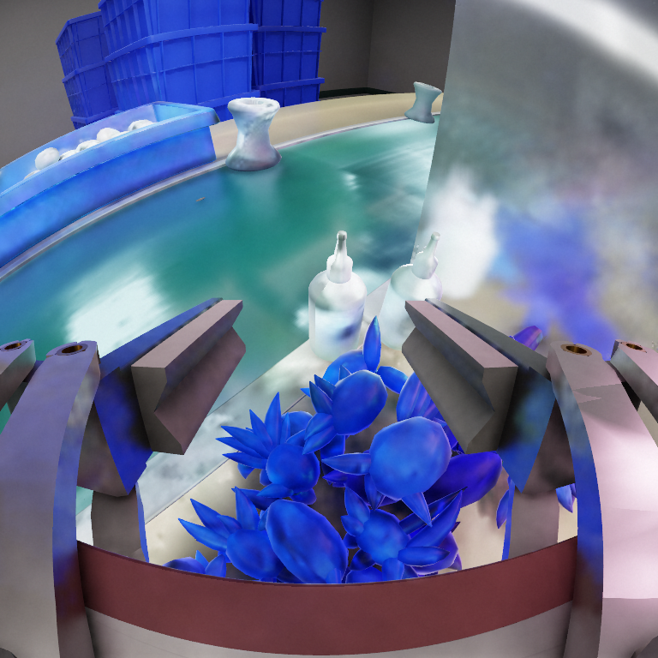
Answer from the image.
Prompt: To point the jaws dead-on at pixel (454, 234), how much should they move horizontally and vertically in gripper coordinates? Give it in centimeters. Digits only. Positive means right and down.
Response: [9.7, -3.6]

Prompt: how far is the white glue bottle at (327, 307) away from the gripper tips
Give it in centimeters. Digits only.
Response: 7.6

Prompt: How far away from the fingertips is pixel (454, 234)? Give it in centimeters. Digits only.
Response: 15.5

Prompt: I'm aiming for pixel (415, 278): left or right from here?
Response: right

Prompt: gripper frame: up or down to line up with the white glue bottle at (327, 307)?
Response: down

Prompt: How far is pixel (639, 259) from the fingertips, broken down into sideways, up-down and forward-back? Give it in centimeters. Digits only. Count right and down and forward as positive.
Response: [18.2, -3.5, 1.3]

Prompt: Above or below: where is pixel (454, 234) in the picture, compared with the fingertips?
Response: above

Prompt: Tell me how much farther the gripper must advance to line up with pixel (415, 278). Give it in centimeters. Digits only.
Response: 8.7

